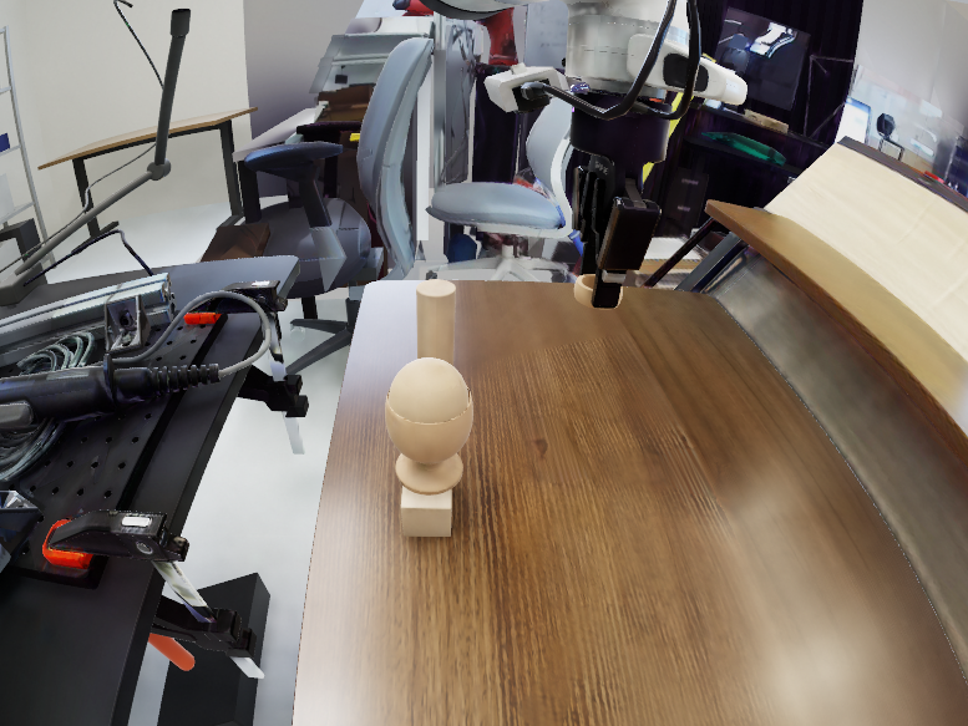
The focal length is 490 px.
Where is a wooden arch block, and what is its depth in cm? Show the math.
Location: (419, 511)
Edge pixels: (401, 511), (451, 511)
Apparent size = 451 - 401 = 50 px
True size ≈ 2.9 cm
Depth = focal length × true size / apparent size = 490 × 2.9 / 50 = 28.4 cm
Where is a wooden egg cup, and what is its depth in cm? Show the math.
Location: (419, 451)
Edge pixels: (393, 443), (466, 439)
Apparent size = √((466 - 393)² + (443 - 439)²) = 73 px
True size ≈ 3.9 cm
Depth = focal length × true size / apparent size = 490 × 3.9 / 73 = 26.2 cm
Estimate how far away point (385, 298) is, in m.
0.526
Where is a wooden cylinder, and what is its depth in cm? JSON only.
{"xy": [441, 313], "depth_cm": 35.1}
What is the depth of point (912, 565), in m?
0.270
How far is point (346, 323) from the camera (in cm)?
152.1
